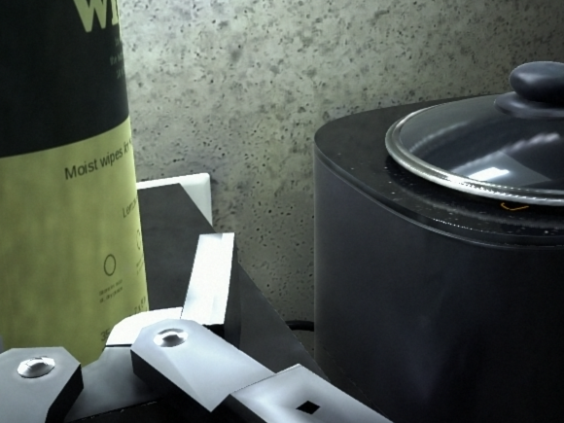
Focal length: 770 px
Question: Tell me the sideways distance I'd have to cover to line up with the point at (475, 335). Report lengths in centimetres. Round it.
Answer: right: 7 centimetres

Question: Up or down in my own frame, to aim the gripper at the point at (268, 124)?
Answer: down

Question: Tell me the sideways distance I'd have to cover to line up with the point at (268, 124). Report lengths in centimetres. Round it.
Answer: left: 4 centimetres

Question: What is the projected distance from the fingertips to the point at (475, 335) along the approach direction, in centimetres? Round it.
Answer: 20 centimetres

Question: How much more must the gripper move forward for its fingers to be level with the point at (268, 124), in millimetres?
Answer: 434 millimetres

